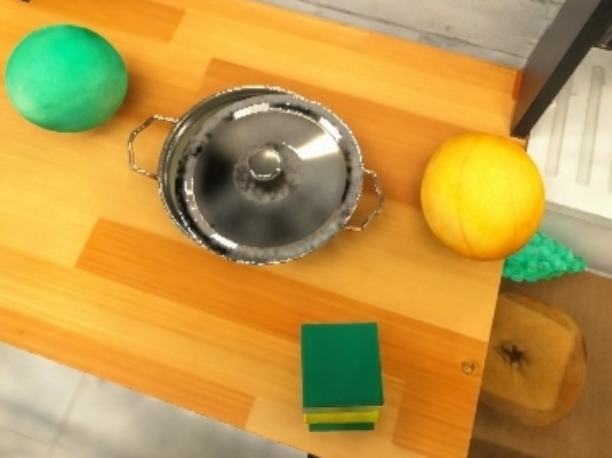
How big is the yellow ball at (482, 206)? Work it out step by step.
Physical size: about 6.5 cm
Opposite edges: (482, 132), (482, 261)
Apparent size = 261 - 132 = 129 px
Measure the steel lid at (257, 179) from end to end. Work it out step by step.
Physical size: about 9.9 cm
Opposite edges: (175, 179), (363, 179)
Apparent size = 363 - 175 = 188 px
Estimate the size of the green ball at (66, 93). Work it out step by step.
Physical size: about 5.8 cm
Opposite edges: (66, 24), (66, 132)
Apparent size = 132 - 24 = 108 px
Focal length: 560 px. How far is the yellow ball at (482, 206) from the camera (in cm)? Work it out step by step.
Depth = focal length * physical size / apparent size = 560 * 6.5 / 129 = 28.2 cm
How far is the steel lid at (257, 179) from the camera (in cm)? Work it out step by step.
Depth = focal length * physical size / apparent size = 560 * 9.9 / 188 = 29.5 cm
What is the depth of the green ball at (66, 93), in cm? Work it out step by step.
Depth = focal length * physical size / apparent size = 560 * 5.8 / 108 = 30.1 cm
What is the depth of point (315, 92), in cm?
35.2
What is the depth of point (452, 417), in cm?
27.4
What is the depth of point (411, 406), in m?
0.277
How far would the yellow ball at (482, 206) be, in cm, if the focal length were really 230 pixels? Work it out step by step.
Depth = focal length * physical size / apparent size = 230 * 6.5 / 129 = 11.6 cm
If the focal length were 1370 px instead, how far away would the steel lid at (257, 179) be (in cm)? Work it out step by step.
Depth = focal length * physical size / apparent size = 1370 * 9.9 / 188 = 72.1 cm
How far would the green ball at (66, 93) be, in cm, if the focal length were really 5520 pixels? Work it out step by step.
Depth = focal length * physical size / apparent size = 5520 * 5.8 / 108 = 296.4 cm
